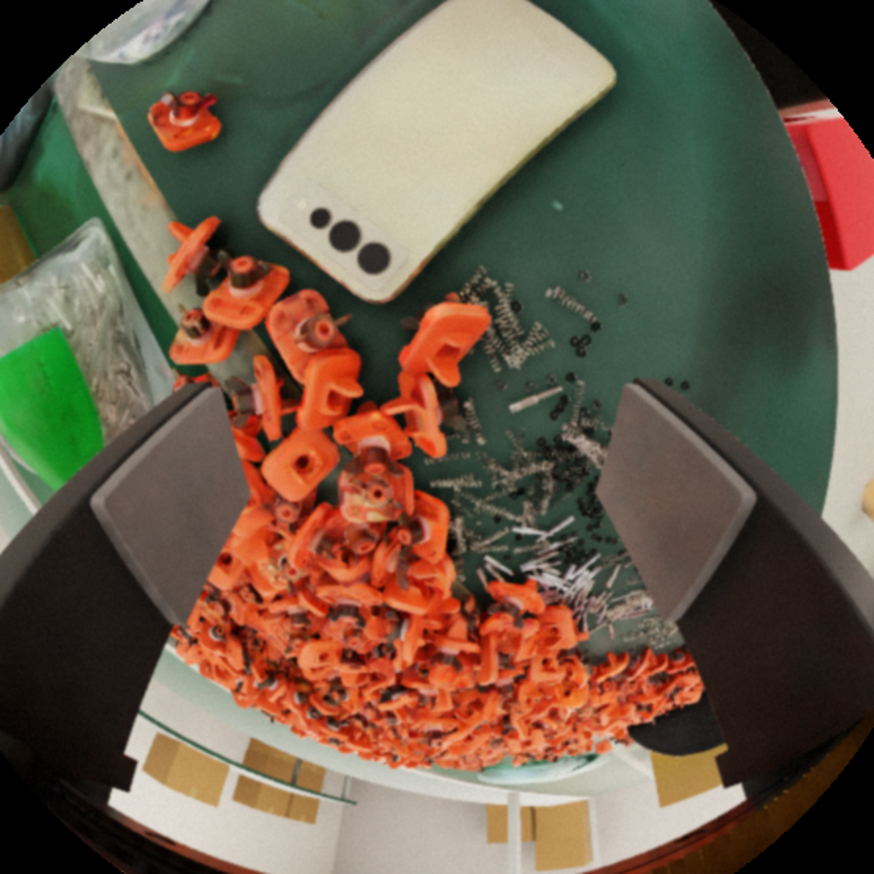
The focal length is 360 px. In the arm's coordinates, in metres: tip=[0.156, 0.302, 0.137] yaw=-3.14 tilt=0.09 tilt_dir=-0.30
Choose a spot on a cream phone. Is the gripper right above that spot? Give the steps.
Cream phone: pixel (458, 71)
Where the gripper would land: (438, 350)
Offset right in the image ≈ 0.007 m
Offset up in the image ≈ 0.112 m
Image right, in the arm's axes = (cos(yaw), sin(yaw)) = (cos(-3.14), sin(-3.14)) = (-1.000, -0.002)
Image up, in the arm's axes = (-sin(yaw), cos(yaw)) = (0.002, -1.000)
Move = offset right * image right + offset up * image up = 0.007 * (-1.000, -0.002) + 0.112 * (0.002, -1.000) = (-0.007, -0.112) m
New position = tip + move = (0.156, 0.302) + (-0.007, -0.112) = (0.149, 0.190) m
Length of the move = sqrt((-0.007)^2 + (-0.112)^2) = 0.112 m
Lined up (within 0.02 m)? 0.112 >= 0.02, so no
